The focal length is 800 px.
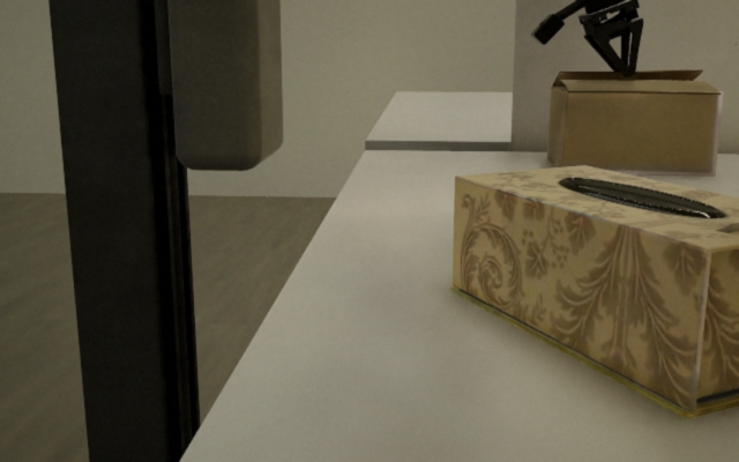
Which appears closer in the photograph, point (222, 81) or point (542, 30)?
point (222, 81)

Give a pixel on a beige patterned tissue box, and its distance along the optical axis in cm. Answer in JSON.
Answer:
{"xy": [564, 261], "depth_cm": 47.3}

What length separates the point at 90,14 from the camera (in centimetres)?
84.5

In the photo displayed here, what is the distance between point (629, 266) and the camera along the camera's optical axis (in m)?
0.42

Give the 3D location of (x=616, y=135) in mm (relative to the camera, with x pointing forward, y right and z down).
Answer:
(1100, 339, -131)

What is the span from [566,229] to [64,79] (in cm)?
61.7

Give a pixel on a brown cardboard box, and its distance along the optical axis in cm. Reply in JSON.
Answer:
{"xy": [607, 136], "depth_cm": 110.1}

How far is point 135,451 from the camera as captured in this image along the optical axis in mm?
961

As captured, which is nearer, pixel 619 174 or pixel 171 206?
pixel 619 174

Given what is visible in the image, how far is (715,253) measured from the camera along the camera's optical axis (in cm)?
38.5

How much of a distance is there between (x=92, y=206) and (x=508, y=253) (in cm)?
54.6

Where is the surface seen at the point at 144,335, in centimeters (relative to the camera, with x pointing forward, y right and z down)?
(92.5, -26.0, 12.1)

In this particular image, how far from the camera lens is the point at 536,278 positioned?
500 millimetres

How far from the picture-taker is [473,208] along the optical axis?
22.00 inches

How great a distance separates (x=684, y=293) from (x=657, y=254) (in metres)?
0.02

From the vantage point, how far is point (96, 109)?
0.87 meters

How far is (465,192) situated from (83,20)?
1.656 feet

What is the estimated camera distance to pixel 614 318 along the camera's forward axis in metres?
0.44

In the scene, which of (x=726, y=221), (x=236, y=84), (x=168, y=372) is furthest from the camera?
(x=168, y=372)
